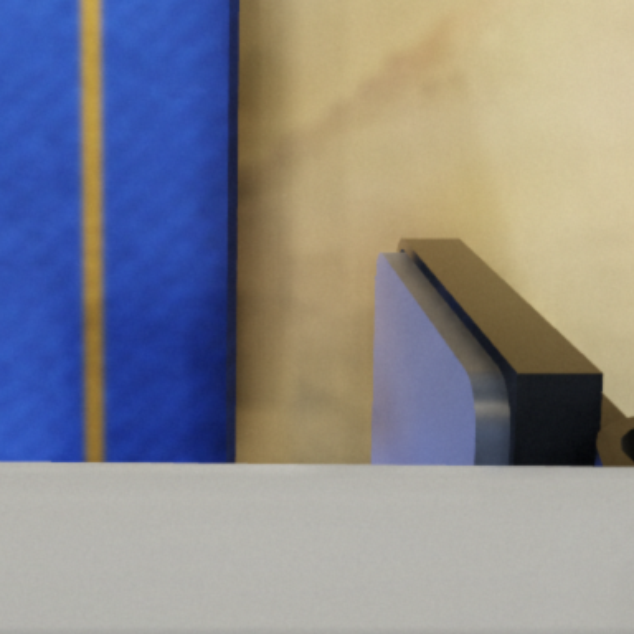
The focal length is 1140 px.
**Question:** Exercise: find the lateral displacement from the fingertips to the point at (611, 17).
**Answer:** 5.3 cm right

**Question:** Say whether the arm needs to shift left or right to align with the point at (349, 385).
**Answer:** right

**Question:** What's the end-effector-frame vertical offset between the gripper's line and the point at (611, 17)?
**Answer:** 3.5 cm up

**Question:** How far must the jaws travel forward to reach the level of the point at (349, 385)?
**Answer:** 3.0 cm

